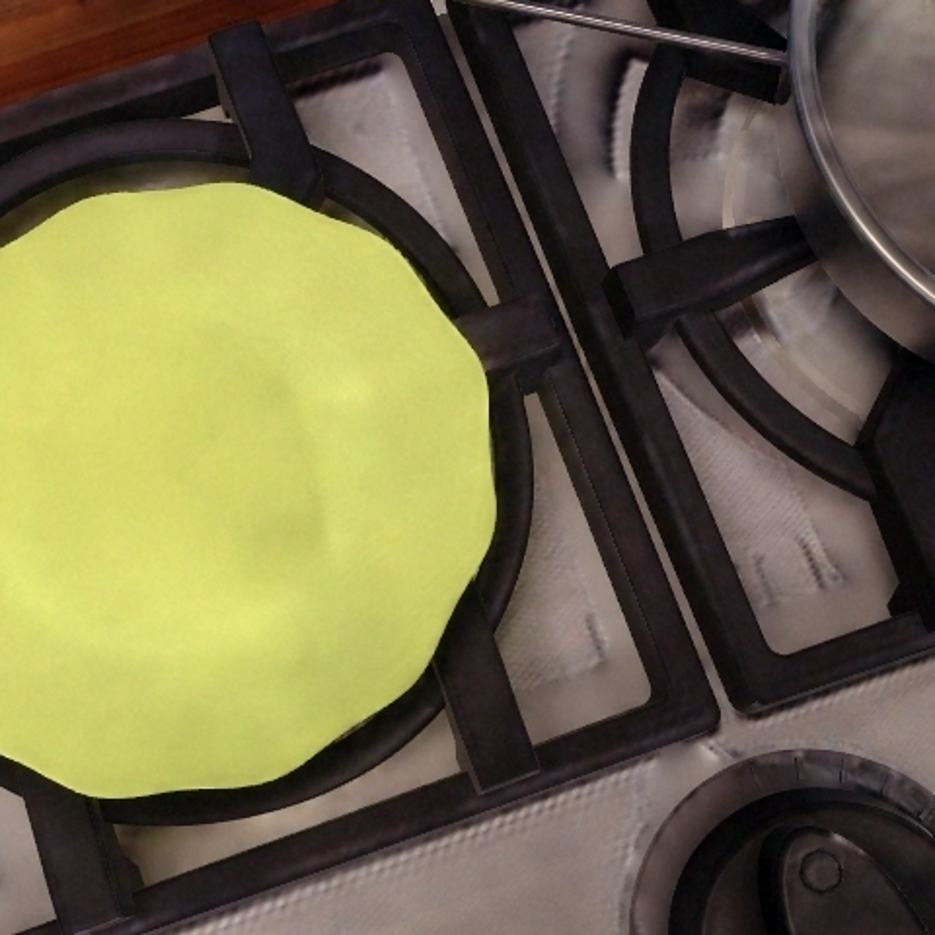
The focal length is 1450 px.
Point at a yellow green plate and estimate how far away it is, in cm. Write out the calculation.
Location: (242, 581)
Edges: (143, 190), (200, 788)
Size in the image = sqrt((200 - 143)^2 + (788 - 190)^2) = 601 px
Real size ≈ 9.3 cm
Distance = focal length * real size / size in the image = 1450 * 9.3 / 601 = 22.4 cm
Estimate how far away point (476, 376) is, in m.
0.22
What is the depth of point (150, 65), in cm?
25.0
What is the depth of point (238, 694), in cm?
21.1
